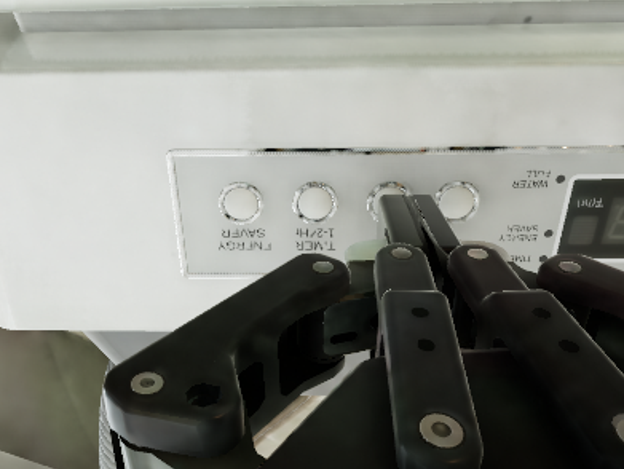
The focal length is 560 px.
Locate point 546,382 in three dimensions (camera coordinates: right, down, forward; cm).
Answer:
(3.5, 2.3, 8.5)

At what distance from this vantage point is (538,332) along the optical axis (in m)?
0.093

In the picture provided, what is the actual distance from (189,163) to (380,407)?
124mm

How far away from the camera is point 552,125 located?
0.181 metres

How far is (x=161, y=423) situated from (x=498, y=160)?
144 millimetres

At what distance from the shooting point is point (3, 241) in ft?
0.652

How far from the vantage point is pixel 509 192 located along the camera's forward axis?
0.191m

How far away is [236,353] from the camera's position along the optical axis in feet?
0.318

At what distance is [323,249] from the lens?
20.0 centimetres

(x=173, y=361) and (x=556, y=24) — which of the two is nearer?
(x=173, y=361)

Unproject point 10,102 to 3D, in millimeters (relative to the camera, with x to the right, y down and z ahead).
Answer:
(-97, -42, 177)

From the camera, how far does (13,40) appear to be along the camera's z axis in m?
0.185

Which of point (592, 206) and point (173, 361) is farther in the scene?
point (592, 206)

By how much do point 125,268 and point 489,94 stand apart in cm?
13.9

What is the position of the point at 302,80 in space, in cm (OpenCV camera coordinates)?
(-0.3, -4.7, 17.5)

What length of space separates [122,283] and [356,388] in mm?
141

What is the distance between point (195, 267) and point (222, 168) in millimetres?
40

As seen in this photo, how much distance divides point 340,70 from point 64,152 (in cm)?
9.5

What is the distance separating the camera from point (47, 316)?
21.3cm

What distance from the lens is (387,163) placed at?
186 mm
